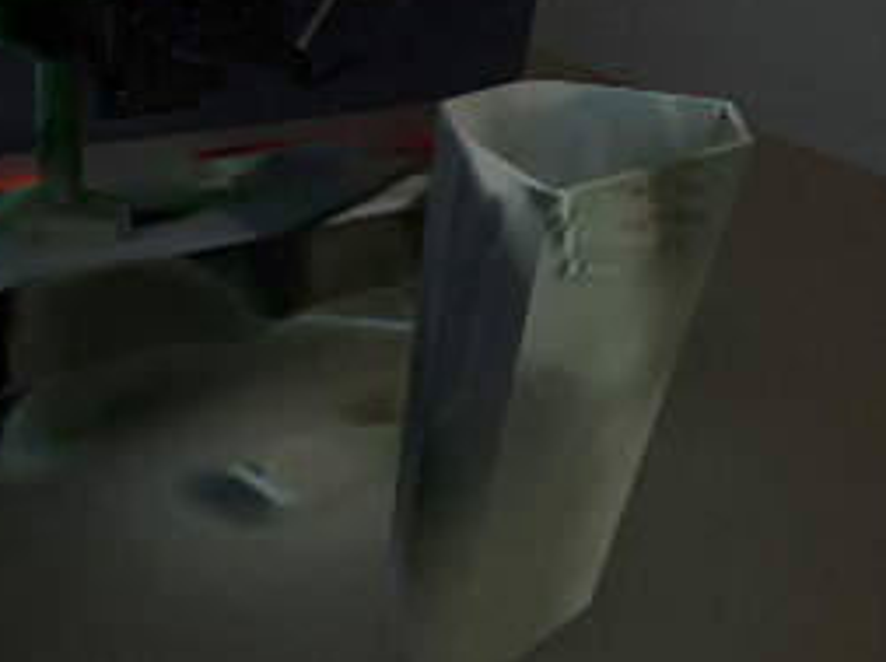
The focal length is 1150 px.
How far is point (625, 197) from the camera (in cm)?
49.9
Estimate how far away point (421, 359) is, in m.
0.59
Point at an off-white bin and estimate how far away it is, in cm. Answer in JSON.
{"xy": [499, 499], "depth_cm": 54.3}
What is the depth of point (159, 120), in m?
1.12
